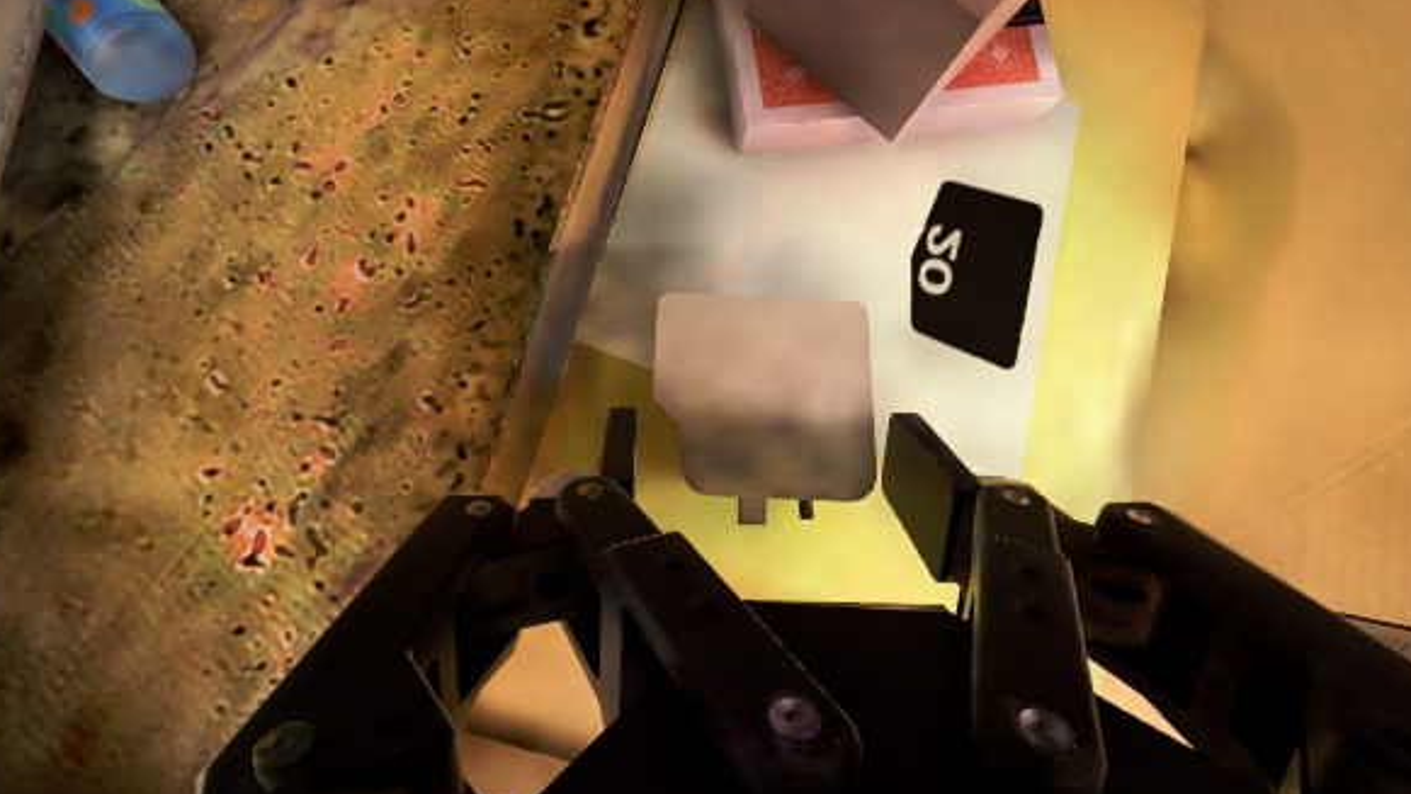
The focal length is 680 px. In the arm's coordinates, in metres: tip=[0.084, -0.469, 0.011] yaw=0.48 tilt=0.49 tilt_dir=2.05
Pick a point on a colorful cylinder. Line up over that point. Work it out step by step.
Colorful cylinder: at (127, 54)
Spot straight below the gripper: (748, 439)
Gap right in the image ≈ -0.191 m
Gap up in the image ≈ 0.112 m
Image right, in the arm's axes = (cos(yaw), sin(yaw)) = (cos(0.48), sin(0.48)) = (0.887, 0.462)
Image up, in the arm's axes = (-sin(yaw), cos(yaw)) = (-0.462, 0.887)
Move = gap right * image right + gap up * image up = -0.191 * (0.887, 0.462) + 0.112 * (-0.462, 0.887) = (-0.221, 0.011) m
Goal = tip + move = (0.084, -0.469) + (-0.221, 0.011) = (-0.137, -0.458) m
Length of the move = sqrt((-0.221)^2 + 0.011^2) = 0.221 m
Lined up before moving (within 0.02 m)? 0.221 >= 0.02, so no
